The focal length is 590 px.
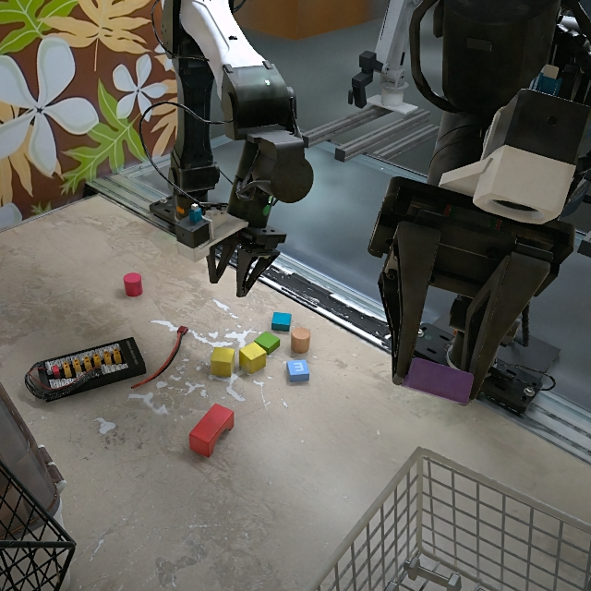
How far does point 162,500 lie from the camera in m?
0.687

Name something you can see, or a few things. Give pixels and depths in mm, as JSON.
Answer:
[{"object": "black wire basket", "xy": [7, 545], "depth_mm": 263}, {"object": "black rectangular case", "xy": [58, 379], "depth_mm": 810}, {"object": "red block", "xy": [207, 427], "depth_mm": 740}, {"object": "purple block", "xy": [428, 380], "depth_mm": 287}, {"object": "blue letter block", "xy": [296, 375], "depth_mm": 844}, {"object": "yellow cube", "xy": [254, 359], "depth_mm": 845}]

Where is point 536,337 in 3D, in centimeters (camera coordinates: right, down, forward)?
(39.1, 6.8, 95.9)

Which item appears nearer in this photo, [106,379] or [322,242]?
[106,379]

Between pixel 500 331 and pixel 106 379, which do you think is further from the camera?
pixel 106 379

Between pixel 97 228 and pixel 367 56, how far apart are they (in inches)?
31.26

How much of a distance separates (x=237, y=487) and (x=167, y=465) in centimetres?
9.2

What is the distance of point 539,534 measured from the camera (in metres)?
0.679

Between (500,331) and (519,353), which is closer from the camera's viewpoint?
(500,331)

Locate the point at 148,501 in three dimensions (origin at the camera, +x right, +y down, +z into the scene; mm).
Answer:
(-171, 239, 685)

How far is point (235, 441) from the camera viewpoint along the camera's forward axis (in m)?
0.761

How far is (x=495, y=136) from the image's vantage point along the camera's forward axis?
25.9 cm

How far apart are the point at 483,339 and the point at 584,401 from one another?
0.657 meters

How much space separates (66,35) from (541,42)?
1.061m

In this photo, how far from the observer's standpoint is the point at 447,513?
27.32 inches

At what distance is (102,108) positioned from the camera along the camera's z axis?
1251 mm

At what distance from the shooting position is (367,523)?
258mm

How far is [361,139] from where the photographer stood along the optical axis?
1.524 meters
